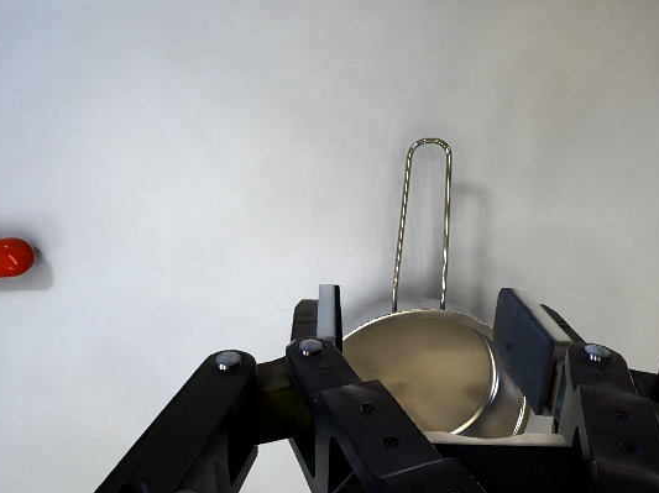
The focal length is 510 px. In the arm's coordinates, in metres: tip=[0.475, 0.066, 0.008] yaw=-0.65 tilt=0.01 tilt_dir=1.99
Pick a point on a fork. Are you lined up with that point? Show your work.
Fork: pixel (19, 255)
Where the gripper would land: (398, 263)
Gap right in the picture ≈ -0.164 m
Gap up in the picture ≈ -0.006 m
Picture right, in the arm's axes = (cos(yaw), sin(yaw)) = (cos(-0.65), sin(-0.65)) = (0.796, -0.605)
Picture up, in the arm's axes = (-sin(yaw), cos(yaw)) = (0.605, 0.796)
Move = gap right * picture right + gap up * picture up = -0.164 * (0.796, -0.605) + (-0.006) * (0.605, 0.796) = (-0.134, 0.094) m
New position = tip + move = (0.475, 0.066) + (-0.134, 0.094) = (0.341, 0.160) m
Length of the move = sqrt((-0.134)^2 + 0.094^2) = 0.164 m
Lined up (within 0.02 m)? 0.164 >= 0.02, so no
